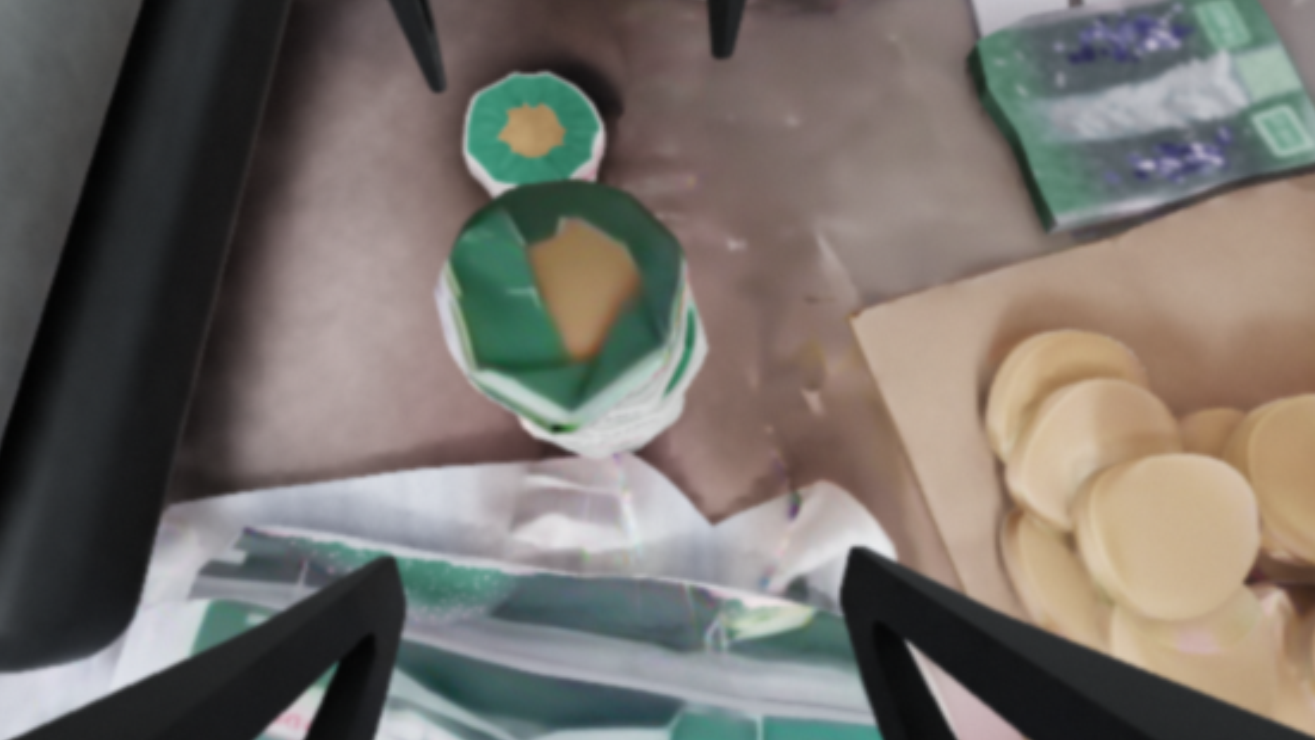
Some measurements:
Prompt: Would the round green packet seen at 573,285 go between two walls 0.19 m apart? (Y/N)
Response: Y

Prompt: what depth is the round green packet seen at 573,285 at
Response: Estimated at 21.8 cm.

